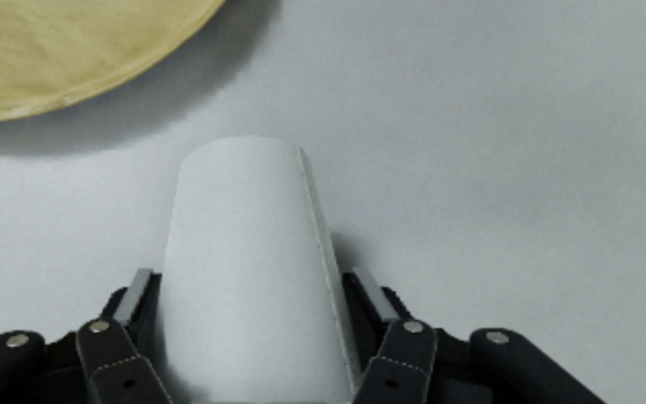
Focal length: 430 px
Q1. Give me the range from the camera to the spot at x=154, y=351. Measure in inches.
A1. 4.8 in

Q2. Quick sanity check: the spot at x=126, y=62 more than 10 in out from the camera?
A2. nope

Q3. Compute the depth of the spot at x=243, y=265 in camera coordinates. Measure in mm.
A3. 123 mm

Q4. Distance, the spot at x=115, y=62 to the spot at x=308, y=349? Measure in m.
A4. 0.181 m

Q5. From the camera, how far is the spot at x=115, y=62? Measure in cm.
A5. 20.9 cm

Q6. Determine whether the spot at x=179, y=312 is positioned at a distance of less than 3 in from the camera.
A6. nope

